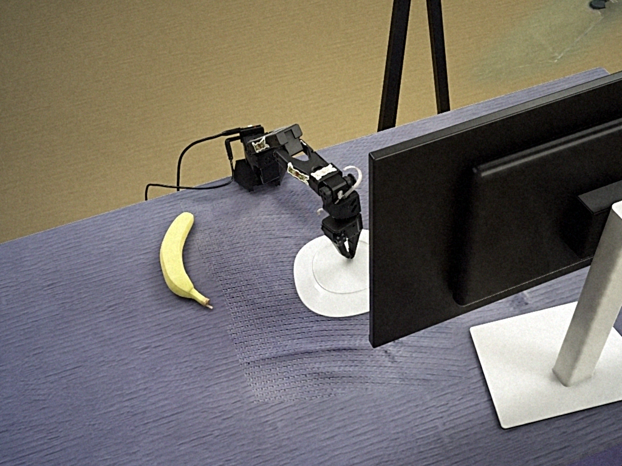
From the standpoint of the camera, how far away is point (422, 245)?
3.484ft

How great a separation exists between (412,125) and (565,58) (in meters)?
1.60

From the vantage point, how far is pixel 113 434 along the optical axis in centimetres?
130.3

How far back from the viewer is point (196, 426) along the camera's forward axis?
1.30m

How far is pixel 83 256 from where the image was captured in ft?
5.14

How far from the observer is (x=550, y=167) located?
39.84 inches

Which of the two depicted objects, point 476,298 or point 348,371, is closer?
point 476,298

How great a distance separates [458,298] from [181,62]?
92.57 inches

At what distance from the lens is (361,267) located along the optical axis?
1.49m

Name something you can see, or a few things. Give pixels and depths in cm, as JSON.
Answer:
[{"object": "yellow banana", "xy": [169, 272], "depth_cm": 148.0}, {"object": "monitor", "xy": [493, 226], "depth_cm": 105.0}]

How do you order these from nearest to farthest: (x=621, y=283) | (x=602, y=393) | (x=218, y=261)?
1. (x=621, y=283)
2. (x=602, y=393)
3. (x=218, y=261)

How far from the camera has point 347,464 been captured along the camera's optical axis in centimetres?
124.6

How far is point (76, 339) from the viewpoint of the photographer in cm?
143.5

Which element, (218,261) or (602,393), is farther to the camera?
(218,261)

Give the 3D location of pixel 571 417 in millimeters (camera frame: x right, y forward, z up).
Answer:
(407, 1279, -288)

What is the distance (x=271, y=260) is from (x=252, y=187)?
18.6 cm

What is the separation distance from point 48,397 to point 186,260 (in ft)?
1.16

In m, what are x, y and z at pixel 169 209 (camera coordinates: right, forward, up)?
(-0.283, 1.644, 0.048)
